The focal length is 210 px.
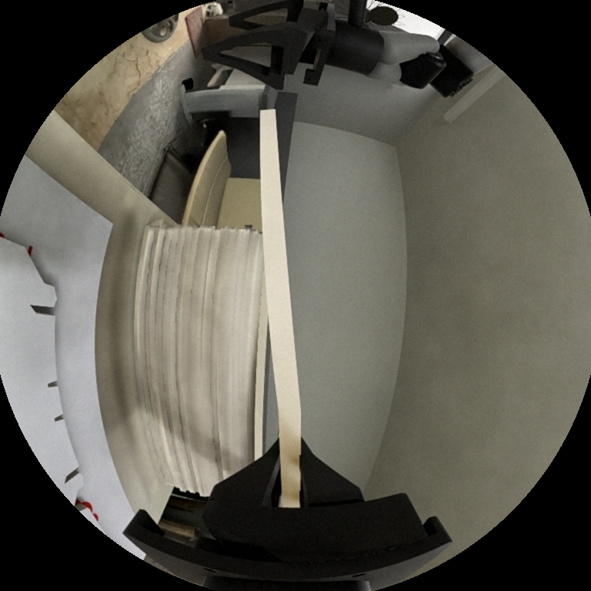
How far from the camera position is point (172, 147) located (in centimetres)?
108.0

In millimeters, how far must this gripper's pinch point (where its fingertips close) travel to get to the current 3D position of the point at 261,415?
149

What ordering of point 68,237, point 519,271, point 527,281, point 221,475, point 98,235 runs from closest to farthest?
point 68,237
point 98,235
point 221,475
point 527,281
point 519,271

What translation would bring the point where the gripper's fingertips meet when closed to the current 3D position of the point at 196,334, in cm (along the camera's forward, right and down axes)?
(13.4, -12.6, -4.9)

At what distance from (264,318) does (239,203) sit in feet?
5.05

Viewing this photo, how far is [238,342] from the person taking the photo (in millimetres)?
259

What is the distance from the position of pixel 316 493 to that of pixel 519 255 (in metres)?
1.98

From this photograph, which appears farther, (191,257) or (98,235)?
(191,257)

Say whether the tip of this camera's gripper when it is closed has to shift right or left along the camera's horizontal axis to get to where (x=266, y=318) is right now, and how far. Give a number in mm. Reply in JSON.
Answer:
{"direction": "left", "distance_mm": 33}

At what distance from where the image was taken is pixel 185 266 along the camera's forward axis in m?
0.25

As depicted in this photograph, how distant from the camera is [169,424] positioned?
24.0 cm

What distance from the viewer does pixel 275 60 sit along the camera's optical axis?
88 mm

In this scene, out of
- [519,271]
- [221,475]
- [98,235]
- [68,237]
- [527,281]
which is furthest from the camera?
[519,271]

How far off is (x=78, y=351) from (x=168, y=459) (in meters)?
0.26

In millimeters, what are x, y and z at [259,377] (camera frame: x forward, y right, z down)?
(254, -46, 105)

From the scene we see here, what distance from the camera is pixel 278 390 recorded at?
0.297ft

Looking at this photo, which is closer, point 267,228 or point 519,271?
point 267,228

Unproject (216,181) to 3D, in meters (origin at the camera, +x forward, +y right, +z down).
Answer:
(1.346, -0.591, -0.851)

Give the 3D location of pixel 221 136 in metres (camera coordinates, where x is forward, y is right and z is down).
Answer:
(1.109, -0.516, -1.104)

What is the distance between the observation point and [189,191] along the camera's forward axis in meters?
1.02

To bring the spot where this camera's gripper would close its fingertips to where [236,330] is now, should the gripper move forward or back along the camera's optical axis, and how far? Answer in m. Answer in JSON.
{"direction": "forward", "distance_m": 0.140}

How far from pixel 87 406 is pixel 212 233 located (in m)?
0.26

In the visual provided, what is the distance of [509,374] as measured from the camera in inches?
36.79

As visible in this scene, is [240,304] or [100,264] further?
[240,304]

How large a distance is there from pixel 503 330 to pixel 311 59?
1980 mm

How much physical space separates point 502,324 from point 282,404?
196.1 centimetres

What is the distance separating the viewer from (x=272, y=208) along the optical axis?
9.9 centimetres
